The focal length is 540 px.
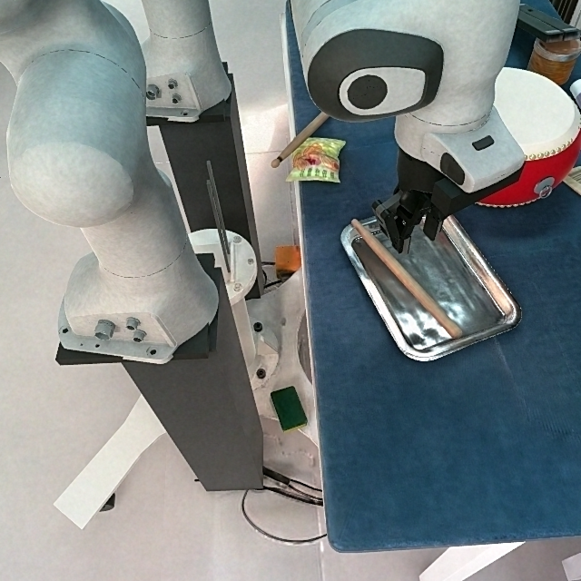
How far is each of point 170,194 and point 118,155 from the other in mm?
157

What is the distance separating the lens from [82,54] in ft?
1.481

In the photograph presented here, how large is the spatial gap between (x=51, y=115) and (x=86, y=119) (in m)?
0.025

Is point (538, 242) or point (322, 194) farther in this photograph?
point (322, 194)

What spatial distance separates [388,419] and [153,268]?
0.336 metres

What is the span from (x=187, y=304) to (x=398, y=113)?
1.210 ft

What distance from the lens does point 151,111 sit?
1.012 meters

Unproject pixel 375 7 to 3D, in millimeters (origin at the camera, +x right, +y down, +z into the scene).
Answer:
(65, -218, 415)

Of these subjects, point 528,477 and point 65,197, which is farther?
point 528,477

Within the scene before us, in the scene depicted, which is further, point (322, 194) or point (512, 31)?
point (322, 194)

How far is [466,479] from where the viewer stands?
619mm

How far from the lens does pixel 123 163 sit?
0.425 m

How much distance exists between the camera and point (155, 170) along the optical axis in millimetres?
508

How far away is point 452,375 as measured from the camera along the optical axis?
27.33 inches

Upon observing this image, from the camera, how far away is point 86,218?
1.435 feet

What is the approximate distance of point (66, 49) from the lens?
1.482ft

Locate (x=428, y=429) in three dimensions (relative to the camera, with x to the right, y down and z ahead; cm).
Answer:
(16.8, 16.9, 65.5)
